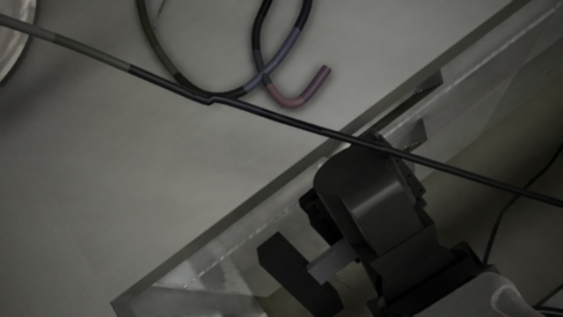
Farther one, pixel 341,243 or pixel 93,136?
pixel 93,136
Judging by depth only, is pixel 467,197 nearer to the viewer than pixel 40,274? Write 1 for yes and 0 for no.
0
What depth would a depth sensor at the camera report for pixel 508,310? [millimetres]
232
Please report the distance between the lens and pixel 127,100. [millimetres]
526
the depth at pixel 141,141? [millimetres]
510
